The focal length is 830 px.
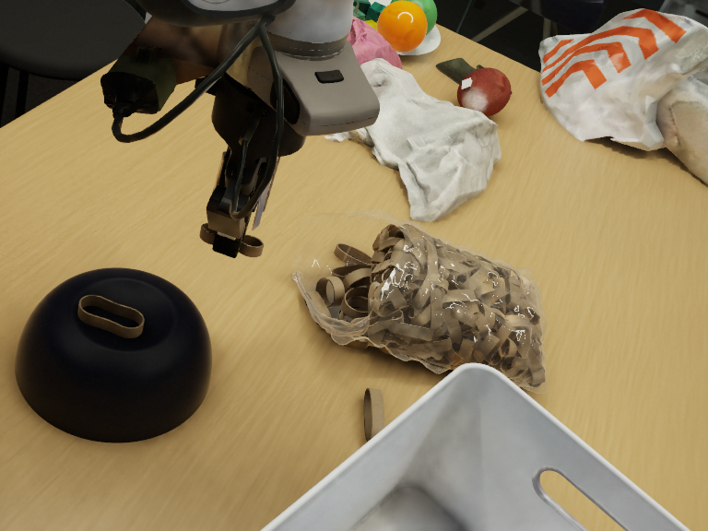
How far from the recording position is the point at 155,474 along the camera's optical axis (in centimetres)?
67.4

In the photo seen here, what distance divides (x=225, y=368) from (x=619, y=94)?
2.770 feet

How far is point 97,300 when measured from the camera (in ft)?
2.27

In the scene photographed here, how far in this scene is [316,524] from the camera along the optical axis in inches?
22.54

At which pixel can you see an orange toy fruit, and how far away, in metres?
(411, 23), 1.289 metres

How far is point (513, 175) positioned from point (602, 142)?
0.25 metres

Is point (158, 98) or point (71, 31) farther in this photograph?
point (71, 31)

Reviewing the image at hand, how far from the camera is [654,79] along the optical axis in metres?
1.26

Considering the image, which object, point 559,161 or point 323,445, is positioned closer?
point 323,445

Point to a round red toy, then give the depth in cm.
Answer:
(478,95), 123.5 cm

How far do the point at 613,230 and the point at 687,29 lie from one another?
351 mm

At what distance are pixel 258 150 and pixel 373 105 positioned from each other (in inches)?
3.88

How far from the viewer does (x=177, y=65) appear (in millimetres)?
572

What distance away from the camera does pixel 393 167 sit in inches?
43.40

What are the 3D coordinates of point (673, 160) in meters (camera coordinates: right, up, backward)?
(0.531, 0.174, -1.376)

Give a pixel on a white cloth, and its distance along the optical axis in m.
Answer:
(457, 157), 1.078 m

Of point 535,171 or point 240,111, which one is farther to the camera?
point 535,171

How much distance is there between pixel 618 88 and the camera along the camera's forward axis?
1.31 metres

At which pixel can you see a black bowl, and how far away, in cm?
[87, 404], 66.0 cm

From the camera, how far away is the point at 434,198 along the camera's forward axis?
3.450 ft

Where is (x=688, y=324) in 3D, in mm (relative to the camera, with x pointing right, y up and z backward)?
(424, -74, -1050)
